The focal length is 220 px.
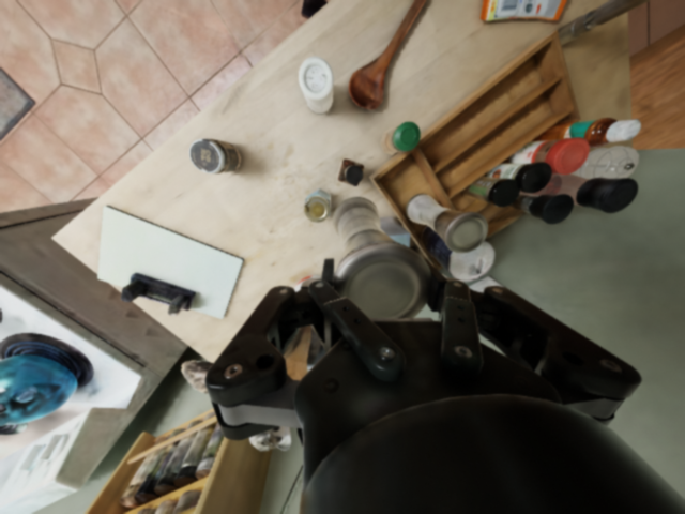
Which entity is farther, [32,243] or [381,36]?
[32,243]

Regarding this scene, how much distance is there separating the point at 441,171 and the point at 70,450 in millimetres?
1037

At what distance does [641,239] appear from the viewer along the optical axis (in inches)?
12.92

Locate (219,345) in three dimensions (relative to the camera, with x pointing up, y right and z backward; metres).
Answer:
(-0.261, -0.362, -0.644)

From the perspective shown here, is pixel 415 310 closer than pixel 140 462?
Yes

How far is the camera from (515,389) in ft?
0.22

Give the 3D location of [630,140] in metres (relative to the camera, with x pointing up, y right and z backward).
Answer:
(0.251, 0.622, -0.470)

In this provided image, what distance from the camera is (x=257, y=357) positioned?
7.4 cm

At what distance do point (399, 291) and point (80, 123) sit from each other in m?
1.91

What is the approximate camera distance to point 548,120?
424mm

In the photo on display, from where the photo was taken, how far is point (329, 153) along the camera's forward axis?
17.76 inches

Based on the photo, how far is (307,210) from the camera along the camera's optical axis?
1.366ft

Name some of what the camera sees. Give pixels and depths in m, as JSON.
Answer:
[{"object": "white board", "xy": [184, 259], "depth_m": 0.522}, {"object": "blue kettle", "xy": [28, 397], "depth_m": 0.530}]

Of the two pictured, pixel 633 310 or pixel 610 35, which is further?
pixel 610 35

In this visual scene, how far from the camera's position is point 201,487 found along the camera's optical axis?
32.6cm

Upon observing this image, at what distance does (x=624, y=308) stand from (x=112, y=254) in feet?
3.03

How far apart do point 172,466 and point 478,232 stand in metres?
0.66

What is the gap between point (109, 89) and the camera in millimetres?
1111
